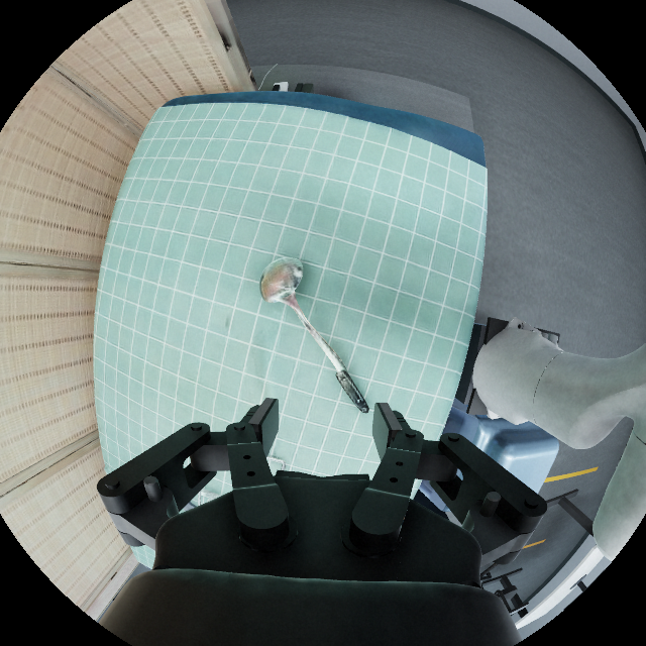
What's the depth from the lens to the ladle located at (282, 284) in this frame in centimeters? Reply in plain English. That's 32.2 centimeters.
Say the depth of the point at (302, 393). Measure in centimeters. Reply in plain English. 38.9 centimeters from the camera.
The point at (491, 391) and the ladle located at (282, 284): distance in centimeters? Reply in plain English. Estimated: 35.5 centimeters.
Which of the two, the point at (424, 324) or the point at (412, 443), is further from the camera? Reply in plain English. The more distant is the point at (424, 324).
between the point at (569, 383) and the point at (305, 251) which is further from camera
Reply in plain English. The point at (305, 251).
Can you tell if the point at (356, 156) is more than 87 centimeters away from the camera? nope
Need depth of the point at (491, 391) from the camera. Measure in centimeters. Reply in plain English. Somewhere near 34.0 centimeters.
